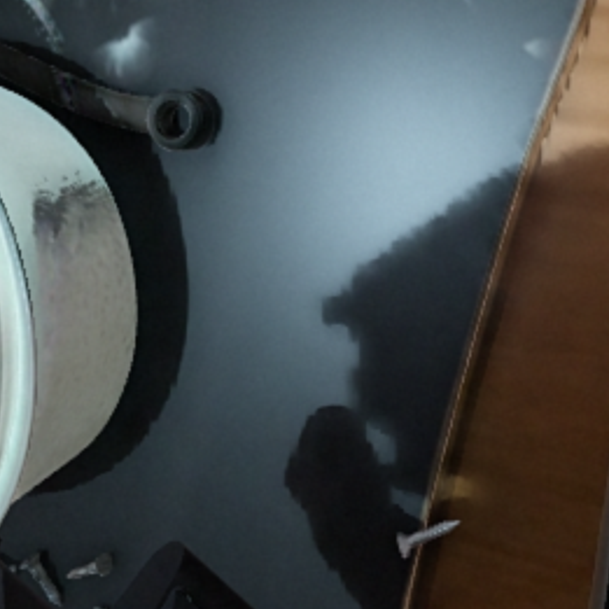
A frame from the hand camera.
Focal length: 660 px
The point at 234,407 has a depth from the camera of 19.9 cm.
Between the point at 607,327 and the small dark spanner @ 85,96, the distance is 15.5 cm.
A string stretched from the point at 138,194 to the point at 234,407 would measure 6.7 cm.
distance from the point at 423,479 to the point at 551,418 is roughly 3.7 cm
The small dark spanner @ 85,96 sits 18.4 cm from the camera.
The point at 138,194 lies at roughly 19.3 cm from the camera.
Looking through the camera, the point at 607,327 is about 16.6 cm away.
